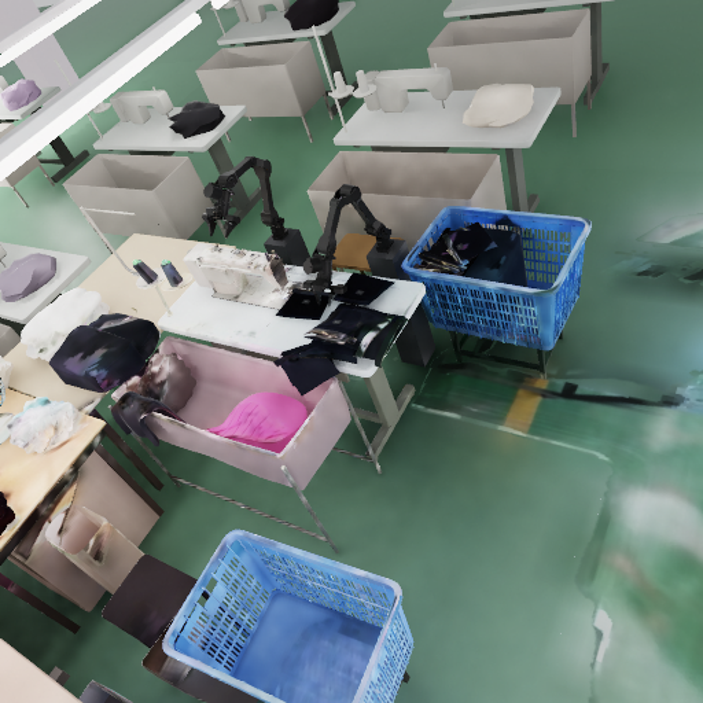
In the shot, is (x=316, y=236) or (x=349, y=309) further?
(x=316, y=236)

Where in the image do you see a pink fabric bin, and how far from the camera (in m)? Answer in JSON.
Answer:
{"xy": [306, 453], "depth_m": 2.476}

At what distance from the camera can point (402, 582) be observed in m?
2.614

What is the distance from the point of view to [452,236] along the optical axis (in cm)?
292.1

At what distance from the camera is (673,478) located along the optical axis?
8.458 ft

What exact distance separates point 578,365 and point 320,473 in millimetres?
1354

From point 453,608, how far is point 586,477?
787mm

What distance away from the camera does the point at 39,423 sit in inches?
107.50

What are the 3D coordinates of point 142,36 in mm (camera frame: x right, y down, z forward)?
(-813, -1224, 2480)

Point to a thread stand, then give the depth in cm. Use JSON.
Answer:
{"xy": [187, 279], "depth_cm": 276.9}

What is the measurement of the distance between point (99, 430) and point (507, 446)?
1797 millimetres

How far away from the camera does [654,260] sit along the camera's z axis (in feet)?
11.181

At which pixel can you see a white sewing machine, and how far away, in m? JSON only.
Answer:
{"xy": [221, 278], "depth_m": 2.892}

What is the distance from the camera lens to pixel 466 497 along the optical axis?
2.790 m

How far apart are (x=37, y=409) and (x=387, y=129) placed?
2374mm

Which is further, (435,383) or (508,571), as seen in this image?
(435,383)

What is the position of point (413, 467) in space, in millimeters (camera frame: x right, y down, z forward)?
(291, 540, 2972)

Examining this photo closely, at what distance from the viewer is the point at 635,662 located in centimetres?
218.5

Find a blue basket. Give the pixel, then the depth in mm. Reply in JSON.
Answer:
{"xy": [540, 320], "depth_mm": 2663}

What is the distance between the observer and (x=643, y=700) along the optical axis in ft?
6.904

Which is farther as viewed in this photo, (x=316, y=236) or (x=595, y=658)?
(x=316, y=236)
